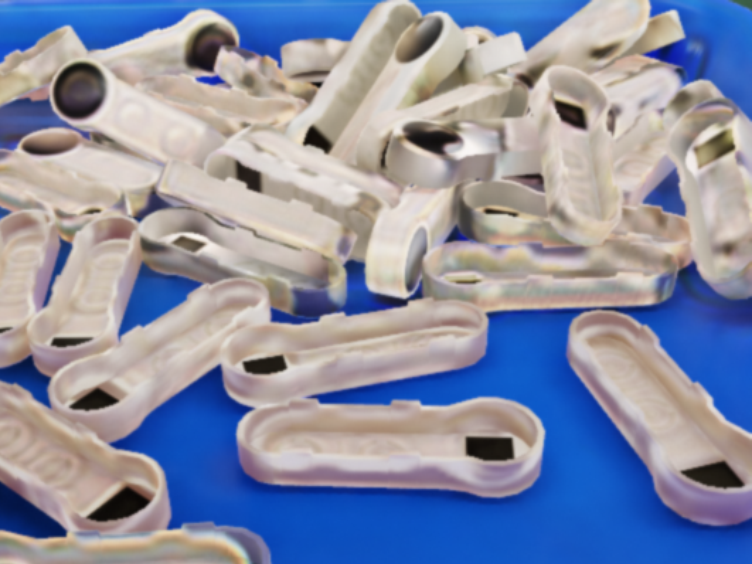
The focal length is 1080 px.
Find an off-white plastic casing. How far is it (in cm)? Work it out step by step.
Position in the image: (486, 286)
Endpoints: (422, 277), (676, 273)
Size in the image = √((676 − 422)² + (277 − 273)²) = 254 px
Actual size ≈ 5.4 cm
Distance = focal length × actual size / size in the image = 1080 × 5.4 / 254 = 23.0 cm
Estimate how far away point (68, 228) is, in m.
0.265
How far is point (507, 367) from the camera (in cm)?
22.0
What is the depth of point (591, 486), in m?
0.192
